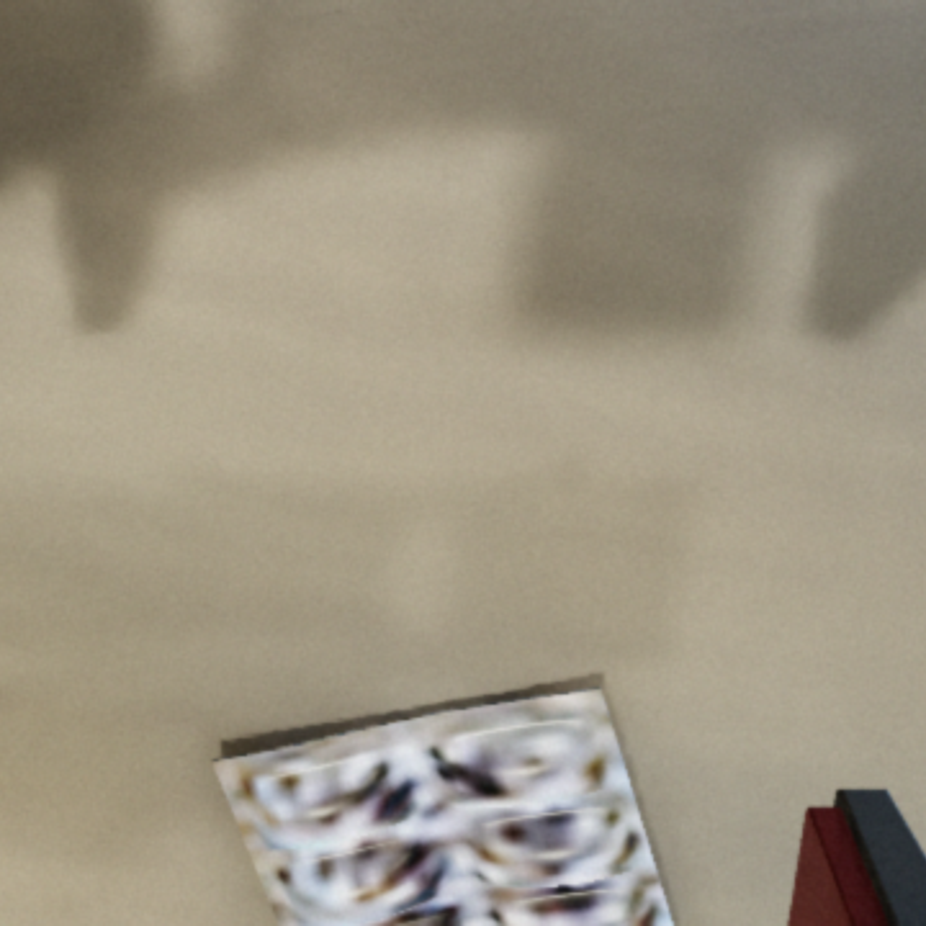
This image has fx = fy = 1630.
forward reach from the gripper tips to the spot at (567, 785): 79 millimetres
jaw alignment to the spot at (505, 906): right 27 millimetres and down 97 millimetres
the spot at (271, 888) distance along gripper axis: 89 millimetres
the spot at (505, 906) distance along gripper axis: 90 millimetres
the spot at (567, 785) side relative to gripper (left/right): right
planar fingertip move to the spot at (271, 888): left 15 millimetres and down 91 millimetres
